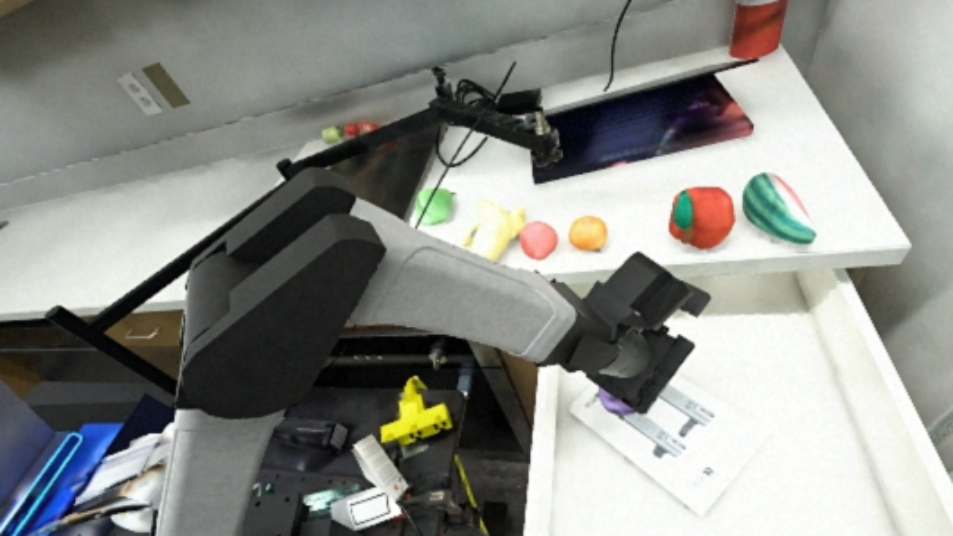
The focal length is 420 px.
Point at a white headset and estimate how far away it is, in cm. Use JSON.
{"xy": [151, 448], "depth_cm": 65.5}
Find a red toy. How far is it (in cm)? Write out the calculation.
Location: (698, 227)
Edge pixels: (702, 187), (702, 249)
Apparent span = 249 - 187 = 62 px
Real span ≈ 7.7 cm
Distance from the camera = focal length * real span / apparent span = 420 * 7.7 / 62 = 52.2 cm
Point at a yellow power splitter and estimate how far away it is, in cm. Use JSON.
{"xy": [418, 412], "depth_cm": 65.2}
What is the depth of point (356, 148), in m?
0.805
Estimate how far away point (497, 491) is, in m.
1.310
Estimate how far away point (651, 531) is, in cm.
51.5
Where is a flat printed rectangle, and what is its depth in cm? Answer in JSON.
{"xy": [693, 430], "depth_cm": 57.0}
